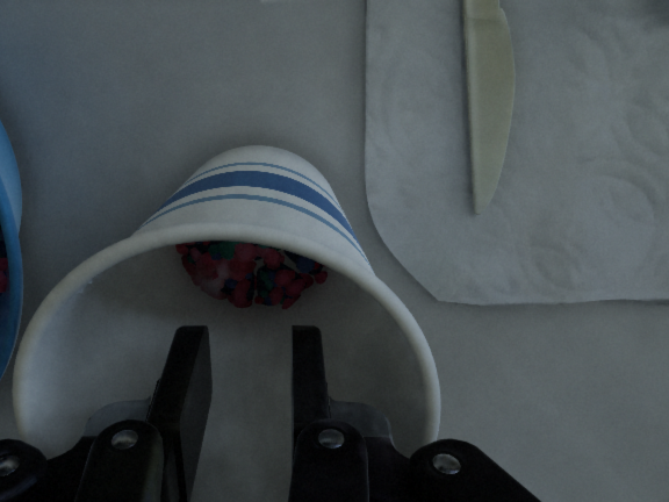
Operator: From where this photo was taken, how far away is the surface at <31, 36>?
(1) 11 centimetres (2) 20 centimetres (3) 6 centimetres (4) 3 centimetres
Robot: 2
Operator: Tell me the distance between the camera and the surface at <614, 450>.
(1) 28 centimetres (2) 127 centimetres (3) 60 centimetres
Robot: 1
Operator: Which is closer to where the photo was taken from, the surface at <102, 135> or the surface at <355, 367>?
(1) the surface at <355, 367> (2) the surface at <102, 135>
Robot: 1
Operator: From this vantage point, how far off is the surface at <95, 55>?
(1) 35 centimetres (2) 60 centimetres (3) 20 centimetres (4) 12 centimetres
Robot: 3
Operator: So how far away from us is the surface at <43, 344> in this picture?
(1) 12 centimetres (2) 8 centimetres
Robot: 1
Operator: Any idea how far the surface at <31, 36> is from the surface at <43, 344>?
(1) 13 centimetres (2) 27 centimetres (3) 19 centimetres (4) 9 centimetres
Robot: 1
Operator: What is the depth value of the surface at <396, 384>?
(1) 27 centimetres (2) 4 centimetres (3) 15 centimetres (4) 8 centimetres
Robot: 3
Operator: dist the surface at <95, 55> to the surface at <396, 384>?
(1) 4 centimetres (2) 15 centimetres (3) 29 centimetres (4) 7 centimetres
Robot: 2
